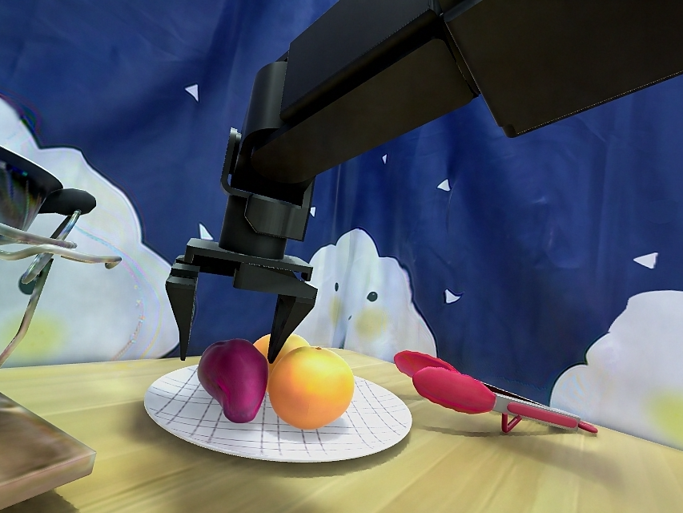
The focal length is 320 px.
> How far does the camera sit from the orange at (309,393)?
roughly 25.1 centimeters
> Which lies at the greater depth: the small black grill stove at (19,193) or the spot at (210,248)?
the spot at (210,248)
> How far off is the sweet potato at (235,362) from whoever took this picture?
roughly 27.4 centimeters
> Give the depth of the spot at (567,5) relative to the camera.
roughly 11.1 centimeters
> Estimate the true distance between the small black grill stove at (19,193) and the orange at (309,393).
roughly 20.7 centimeters
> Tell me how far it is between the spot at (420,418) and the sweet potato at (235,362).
roughly 20.6 centimeters
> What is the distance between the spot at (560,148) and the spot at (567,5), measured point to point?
roughly 43.0 centimeters
